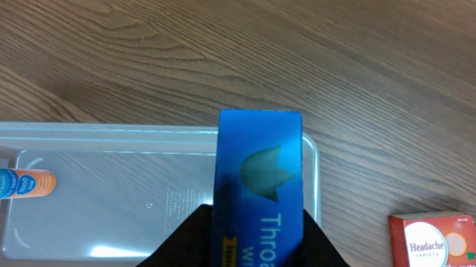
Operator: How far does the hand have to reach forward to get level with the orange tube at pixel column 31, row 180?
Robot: The fingertips would draw even with the orange tube at pixel column 31, row 180 after a forward move of 13.0 cm.
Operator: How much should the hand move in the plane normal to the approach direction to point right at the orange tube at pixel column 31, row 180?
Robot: The sideways and vertical offset from the gripper's axis to the orange tube at pixel column 31, row 180 is 21.3 cm left and 8.0 cm down.
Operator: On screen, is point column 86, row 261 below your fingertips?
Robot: Yes.
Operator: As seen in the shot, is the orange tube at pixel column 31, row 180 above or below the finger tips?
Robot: The orange tube at pixel column 31, row 180 appears above the finger tips in the shot.
